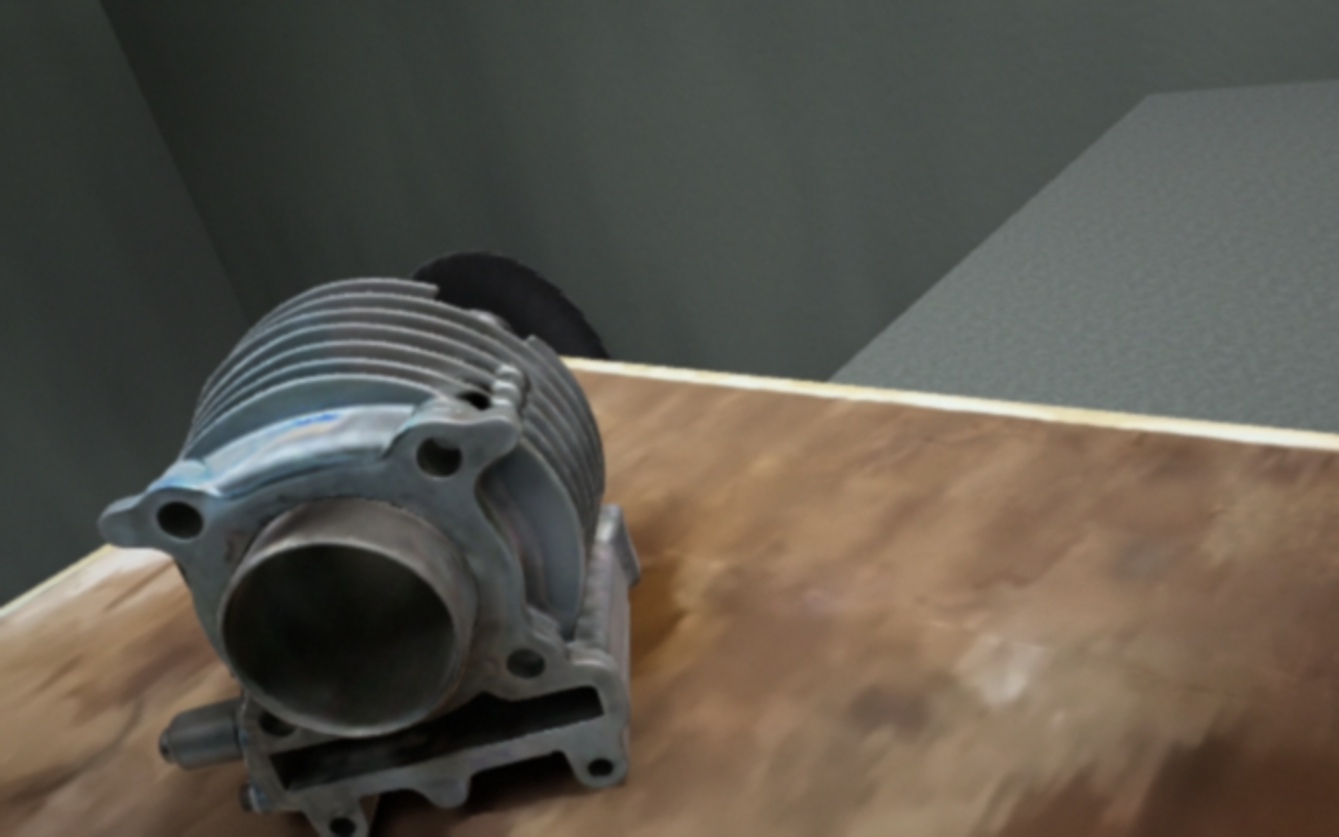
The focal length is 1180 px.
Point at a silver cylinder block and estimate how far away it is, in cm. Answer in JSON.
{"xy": [394, 444], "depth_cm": 27.2}
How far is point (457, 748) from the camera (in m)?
0.313
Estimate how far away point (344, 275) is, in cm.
183.5
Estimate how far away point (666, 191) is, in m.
1.313
